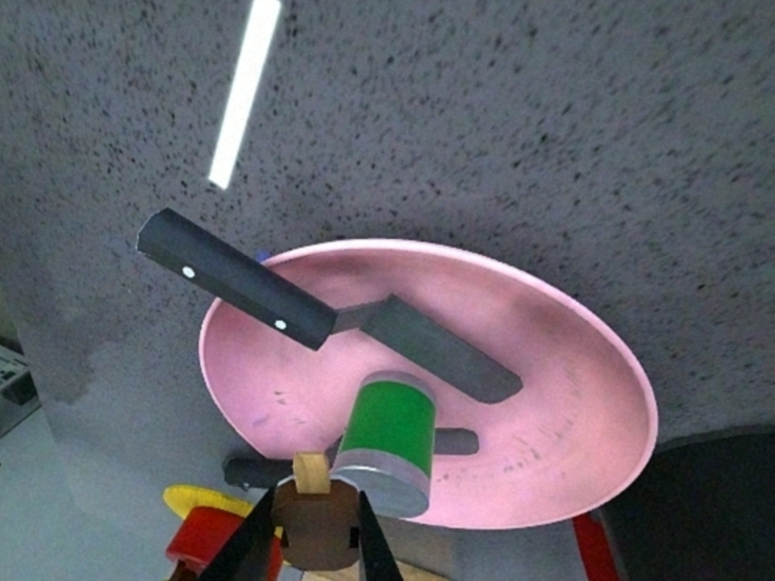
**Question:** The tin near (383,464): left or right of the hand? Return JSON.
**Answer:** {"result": "right"}

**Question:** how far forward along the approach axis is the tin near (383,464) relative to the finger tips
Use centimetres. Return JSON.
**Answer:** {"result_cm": 3.1}

